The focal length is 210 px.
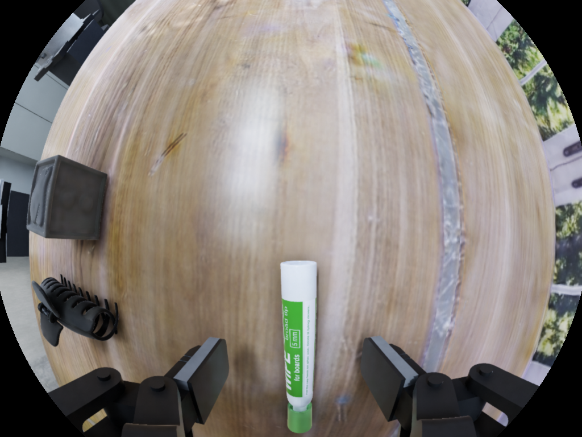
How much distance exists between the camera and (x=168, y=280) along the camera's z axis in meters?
0.11

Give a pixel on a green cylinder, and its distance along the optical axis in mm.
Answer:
(298, 420), 85 mm

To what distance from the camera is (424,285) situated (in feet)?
0.36

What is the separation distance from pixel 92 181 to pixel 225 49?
0.498 ft

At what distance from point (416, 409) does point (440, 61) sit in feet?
0.86

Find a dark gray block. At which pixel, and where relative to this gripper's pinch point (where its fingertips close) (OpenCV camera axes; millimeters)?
(61,207), offset (-154, -71, -4)

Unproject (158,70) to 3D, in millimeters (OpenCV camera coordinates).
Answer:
(-122, -136, 128)

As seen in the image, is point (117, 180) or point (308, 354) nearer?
point (308, 354)

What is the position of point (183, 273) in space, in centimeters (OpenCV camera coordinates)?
(-6.5, 3.3, 11.1)

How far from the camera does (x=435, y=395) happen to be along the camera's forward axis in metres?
0.03

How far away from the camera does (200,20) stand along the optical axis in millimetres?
135

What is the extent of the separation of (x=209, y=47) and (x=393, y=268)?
0.743ft

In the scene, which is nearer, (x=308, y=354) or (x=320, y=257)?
(x=308, y=354)

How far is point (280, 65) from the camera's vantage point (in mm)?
125

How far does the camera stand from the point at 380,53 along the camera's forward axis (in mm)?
127

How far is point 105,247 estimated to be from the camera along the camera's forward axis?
0.11m

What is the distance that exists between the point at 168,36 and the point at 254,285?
0.864 feet

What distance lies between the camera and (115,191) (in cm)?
11.7
